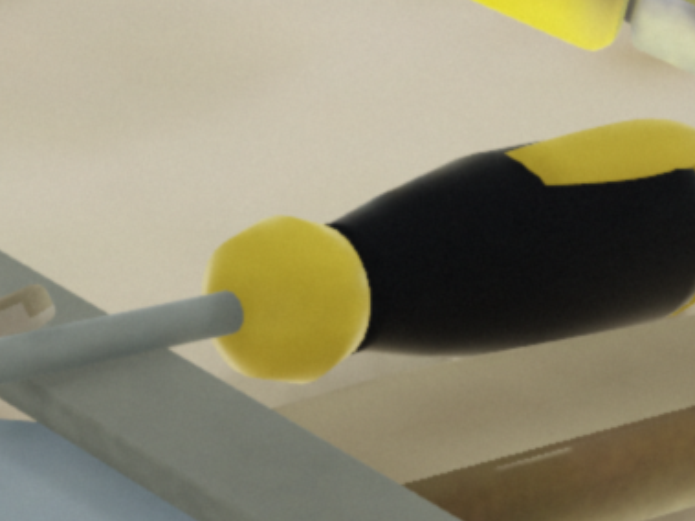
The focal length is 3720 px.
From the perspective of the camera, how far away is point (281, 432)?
1.447 feet

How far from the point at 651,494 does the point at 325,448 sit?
1.85 inches

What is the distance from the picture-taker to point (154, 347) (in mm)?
460

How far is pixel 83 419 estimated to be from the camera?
0.44 m

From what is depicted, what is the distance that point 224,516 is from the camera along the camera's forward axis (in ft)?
1.39

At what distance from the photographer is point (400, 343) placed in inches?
19.00

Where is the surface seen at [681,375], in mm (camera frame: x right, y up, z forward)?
(42, -14, 471)

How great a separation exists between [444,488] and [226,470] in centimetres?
2.8

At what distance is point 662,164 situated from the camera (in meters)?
0.51

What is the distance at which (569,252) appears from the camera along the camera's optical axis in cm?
49.1

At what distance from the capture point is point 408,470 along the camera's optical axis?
444 millimetres

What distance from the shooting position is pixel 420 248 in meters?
0.48

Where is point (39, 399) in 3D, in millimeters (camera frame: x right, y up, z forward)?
(-37, -17, 449)

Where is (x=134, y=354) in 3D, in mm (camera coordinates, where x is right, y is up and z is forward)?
(-26, -12, 459)
